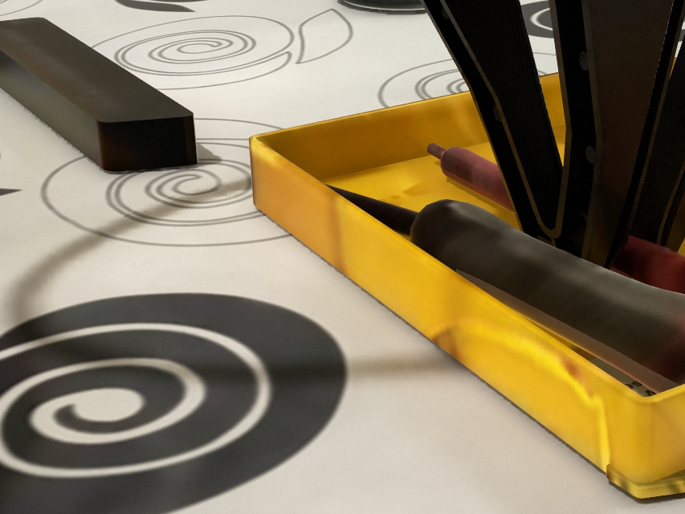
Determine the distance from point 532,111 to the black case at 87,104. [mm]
Around 115 mm.
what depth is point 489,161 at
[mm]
Close to 283 mm.
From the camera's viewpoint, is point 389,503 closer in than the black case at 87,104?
Yes
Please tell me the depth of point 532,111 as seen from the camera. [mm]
Looks like 245 mm.
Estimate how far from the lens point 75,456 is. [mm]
Approximately 207 mm.
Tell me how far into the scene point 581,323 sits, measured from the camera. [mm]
Maybe 214 mm.
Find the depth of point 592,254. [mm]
That's 235 mm.
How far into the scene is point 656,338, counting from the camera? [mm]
202 mm, roughly.
